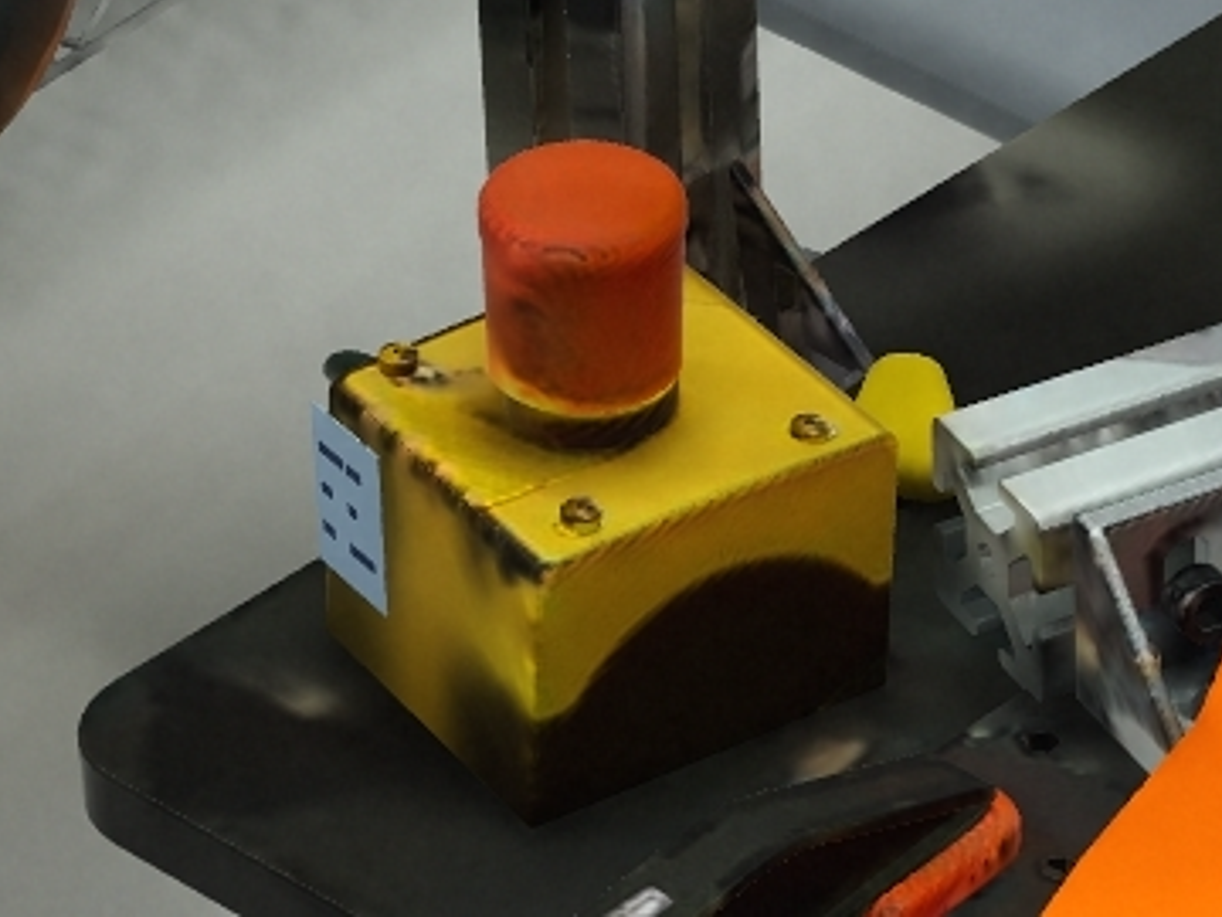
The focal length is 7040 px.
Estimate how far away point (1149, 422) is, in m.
1.256
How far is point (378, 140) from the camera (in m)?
2.771
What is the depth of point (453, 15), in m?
2.851
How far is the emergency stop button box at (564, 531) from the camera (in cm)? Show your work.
Real size ≈ 9.4 cm
Opposite edges: (384, 684), (785, 346)
Size in the image = √((785 − 384)² + (684 − 346)²) = 524 px
Depth = focal length × real size ÷ size in the image = 7040 × 9.4 ÷ 524 = 126.3 cm
